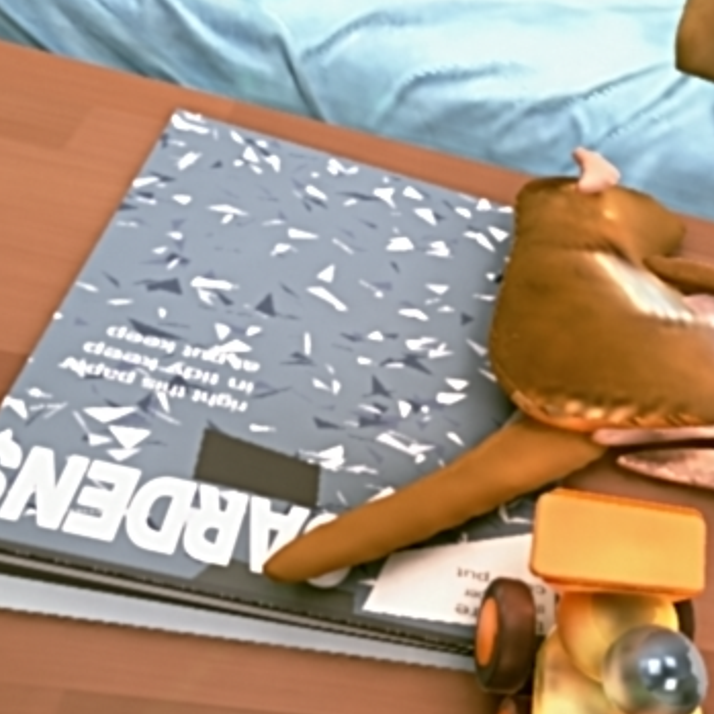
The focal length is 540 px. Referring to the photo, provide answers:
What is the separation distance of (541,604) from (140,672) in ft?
0.498

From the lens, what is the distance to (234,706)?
0.578 feet

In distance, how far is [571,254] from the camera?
280 millimetres

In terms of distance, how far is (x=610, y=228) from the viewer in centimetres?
30.2

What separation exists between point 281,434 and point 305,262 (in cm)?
10.6

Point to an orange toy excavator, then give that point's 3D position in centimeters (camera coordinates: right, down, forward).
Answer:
(641, 670), at (7.7, 8.5, 11.6)

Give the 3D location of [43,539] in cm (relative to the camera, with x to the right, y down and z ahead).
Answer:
(-11.1, 7.4, 21.6)

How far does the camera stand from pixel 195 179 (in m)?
0.356

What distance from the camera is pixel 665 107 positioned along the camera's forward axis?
570mm

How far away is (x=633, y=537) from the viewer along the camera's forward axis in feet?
0.449

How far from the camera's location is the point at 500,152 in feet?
2.013

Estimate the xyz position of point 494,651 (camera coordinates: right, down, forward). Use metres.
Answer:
(0.045, 0.099, 0.153)

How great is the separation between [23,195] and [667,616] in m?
0.359

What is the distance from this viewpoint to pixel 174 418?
0.252m
